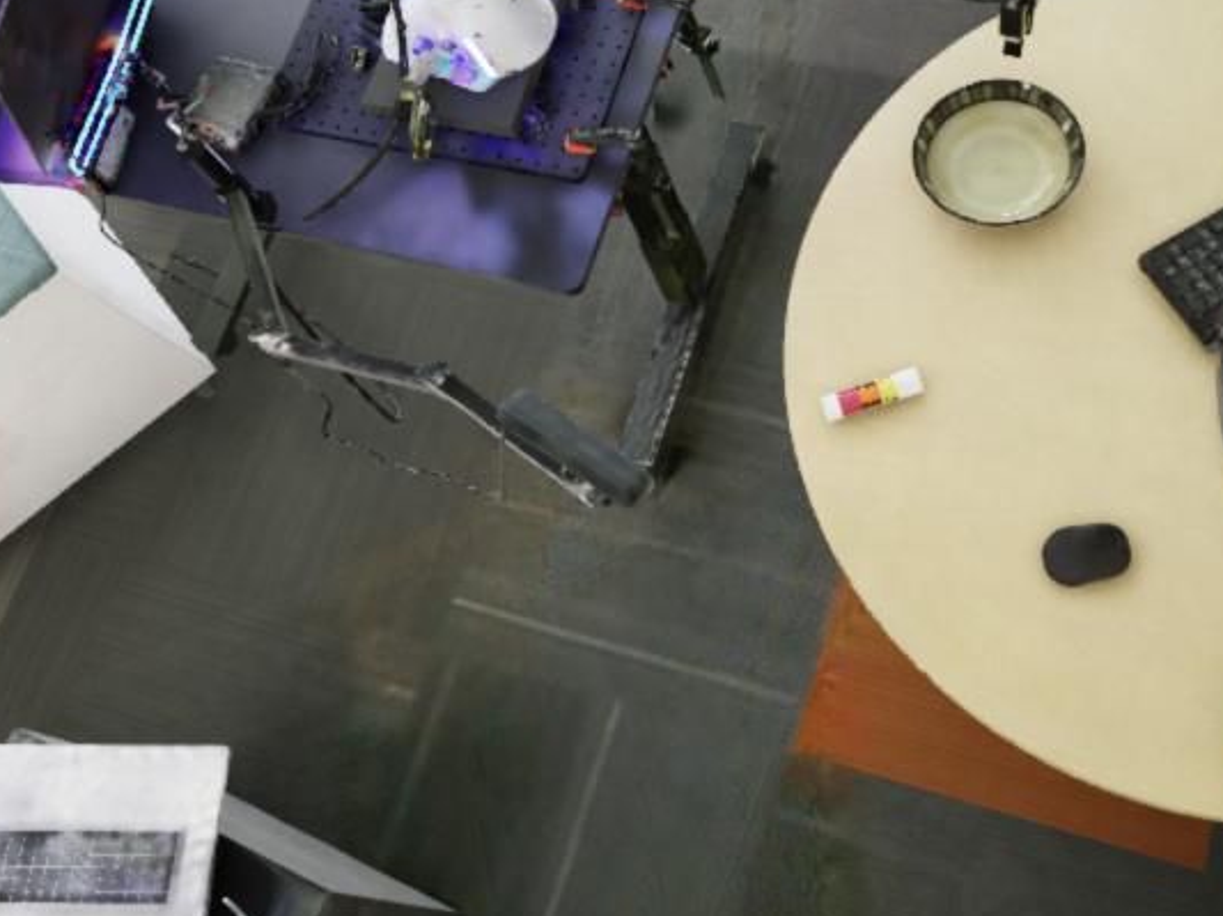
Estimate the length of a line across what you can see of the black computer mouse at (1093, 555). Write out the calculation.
True span ≈ 9.3 cm
Edges: (1041, 555), (1131, 555)
Span in the image = 1131 - 1041 = 90 px
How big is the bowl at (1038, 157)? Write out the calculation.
True span ≈ 20.2 cm
Edges: (911, 152), (1085, 152)
Span in the image = 1085 - 911 = 174 px
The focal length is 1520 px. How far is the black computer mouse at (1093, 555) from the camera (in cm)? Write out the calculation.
Distance = focal length · true span / span in the image = 1520 · 9.3 / 90 = 157.1 cm
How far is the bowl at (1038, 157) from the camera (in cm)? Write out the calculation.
Distance = focal length · true span / span in the image = 1520 · 20.2 / 174 = 176.5 cm
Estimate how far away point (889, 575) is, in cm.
168.1
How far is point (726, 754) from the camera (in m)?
2.353
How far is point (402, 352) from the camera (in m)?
2.723
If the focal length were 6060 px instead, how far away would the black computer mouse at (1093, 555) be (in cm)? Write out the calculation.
Distance = focal length · true span / span in the image = 6060 · 9.3 / 90 = 626.2 cm
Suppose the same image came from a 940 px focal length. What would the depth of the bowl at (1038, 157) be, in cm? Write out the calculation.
Distance = focal length · true span / span in the image = 940 · 20.2 / 174 = 109.1 cm
